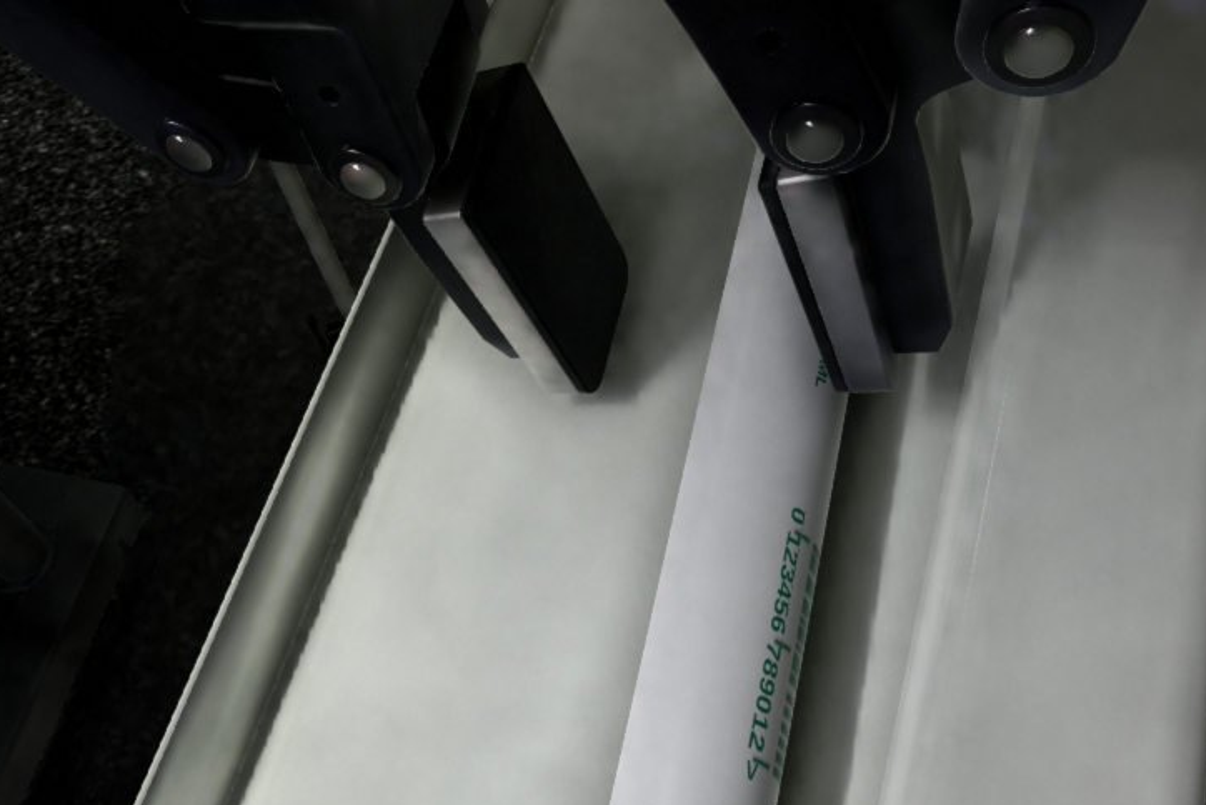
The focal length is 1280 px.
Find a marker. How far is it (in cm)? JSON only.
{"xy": [762, 487], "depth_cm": 14.2}
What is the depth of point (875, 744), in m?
0.145
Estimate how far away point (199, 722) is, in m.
0.146
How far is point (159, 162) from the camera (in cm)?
110.4
